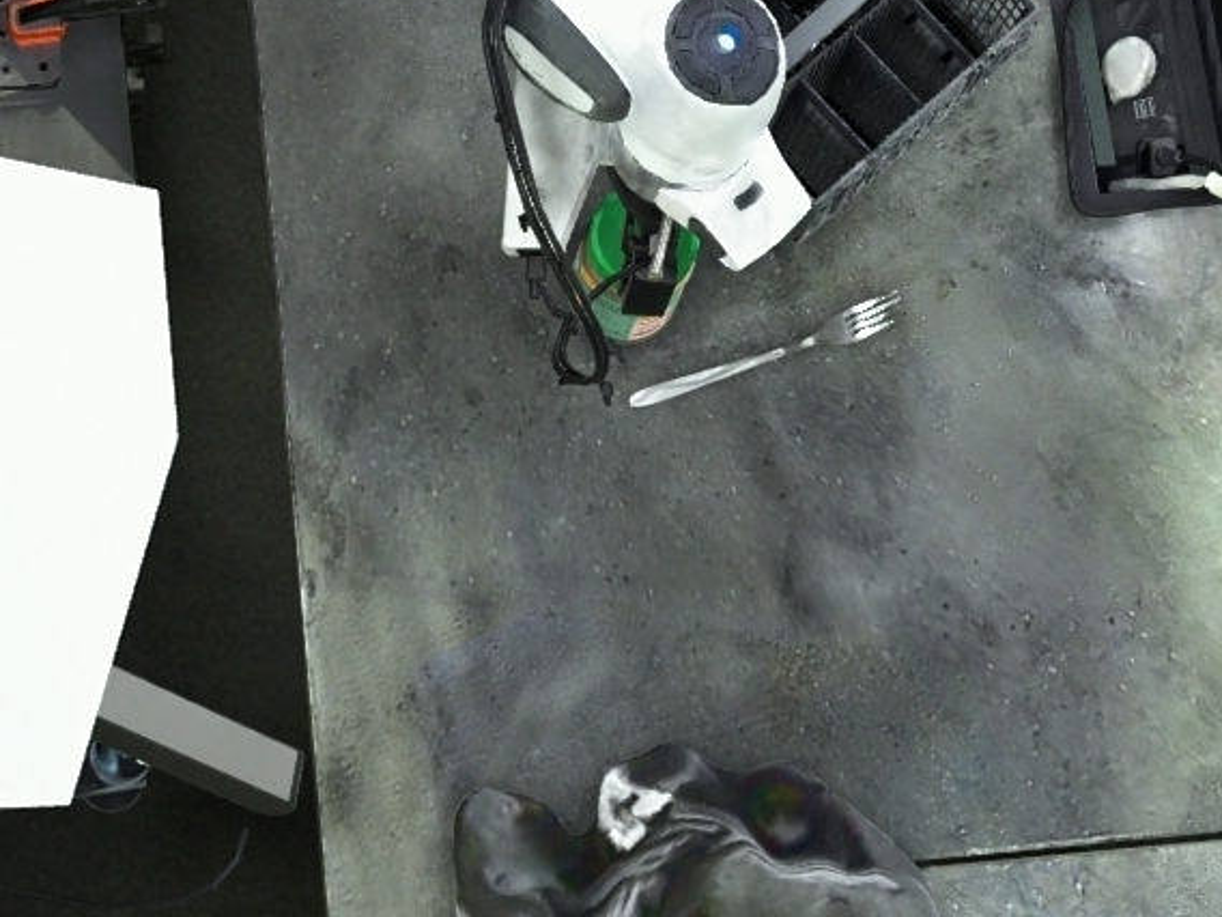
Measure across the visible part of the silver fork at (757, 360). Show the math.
Physical size ~ 19.4 cm
Edge pixels: (637, 408), (900, 305)
Size in the image = sqrt((900 - 637)**2 + (408 - 305)**2) = 282 px
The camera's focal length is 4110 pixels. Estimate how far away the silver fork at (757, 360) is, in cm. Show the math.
Distance from the camera = focal length * physical size / size in the image = 4110 * 19.4 / 282 = 282.7 cm
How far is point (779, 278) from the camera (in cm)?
280.4
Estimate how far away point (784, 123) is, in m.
2.787
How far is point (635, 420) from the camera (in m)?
2.757
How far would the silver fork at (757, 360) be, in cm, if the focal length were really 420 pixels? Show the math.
Distance from the camera = focal length * physical size / size in the image = 420 * 19.4 / 282 = 28.9 cm
